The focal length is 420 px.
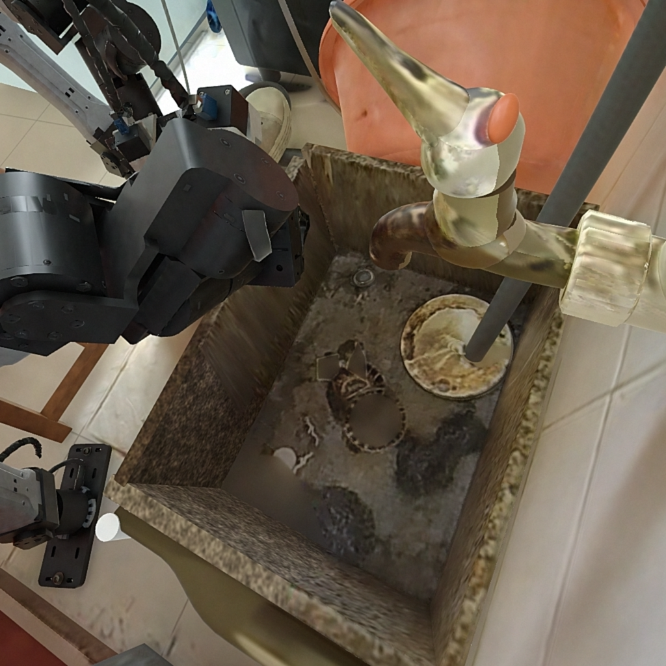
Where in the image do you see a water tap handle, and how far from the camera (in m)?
(464,138), 0.101 m

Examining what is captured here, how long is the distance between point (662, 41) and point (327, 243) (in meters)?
0.466

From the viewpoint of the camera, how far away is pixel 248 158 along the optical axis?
225mm

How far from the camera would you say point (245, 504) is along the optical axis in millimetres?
565

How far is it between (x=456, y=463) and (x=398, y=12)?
52.0 cm

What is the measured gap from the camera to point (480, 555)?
1.064ft

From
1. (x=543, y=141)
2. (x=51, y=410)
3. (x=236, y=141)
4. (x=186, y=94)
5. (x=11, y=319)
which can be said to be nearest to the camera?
(x=11, y=319)

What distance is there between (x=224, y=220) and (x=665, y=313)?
0.603ft

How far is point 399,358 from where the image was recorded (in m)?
0.617

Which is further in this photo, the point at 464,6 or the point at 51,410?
the point at 51,410

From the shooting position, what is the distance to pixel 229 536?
38.9 centimetres

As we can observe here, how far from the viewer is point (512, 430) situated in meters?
0.380

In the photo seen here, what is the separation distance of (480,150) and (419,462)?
1.680 ft

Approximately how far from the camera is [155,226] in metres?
0.207

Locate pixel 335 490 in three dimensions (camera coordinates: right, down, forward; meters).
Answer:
(0.003, 0.211, 0.565)

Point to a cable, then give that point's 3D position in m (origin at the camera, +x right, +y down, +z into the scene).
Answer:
(306, 59), at (-0.038, -0.382, 0.588)

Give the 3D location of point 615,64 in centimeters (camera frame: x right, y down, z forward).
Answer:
(31.0, -29.5, 46.3)

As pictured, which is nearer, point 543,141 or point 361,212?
point 543,141

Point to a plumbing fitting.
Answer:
[606, 254]

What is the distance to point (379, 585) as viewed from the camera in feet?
1.566
